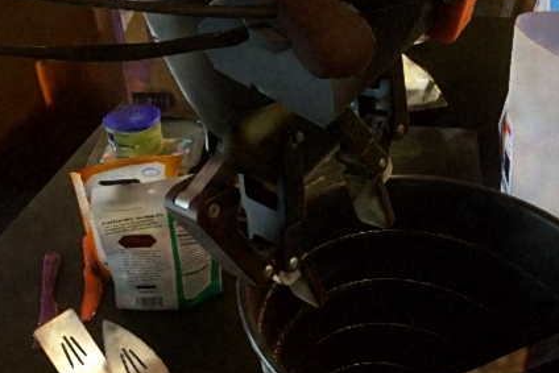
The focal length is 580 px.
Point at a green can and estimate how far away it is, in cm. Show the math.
Pixel: (123, 115)
Endpoints: (102, 119), (160, 119)
Apparent size = 160 − 102 = 58 px
Actual size ≈ 9.3 cm
Depth = focal length × actual size ÷ apparent size = 580 × 9.3 ÷ 58 = 93.0 cm
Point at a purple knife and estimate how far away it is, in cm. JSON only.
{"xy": [52, 266], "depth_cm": 83.2}
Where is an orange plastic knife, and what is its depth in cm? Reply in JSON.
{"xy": [88, 272], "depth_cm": 82.3}
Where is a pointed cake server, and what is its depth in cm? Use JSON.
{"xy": [117, 336], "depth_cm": 69.8}
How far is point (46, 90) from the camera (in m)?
1.944
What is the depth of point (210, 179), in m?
0.237
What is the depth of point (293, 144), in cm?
24.5
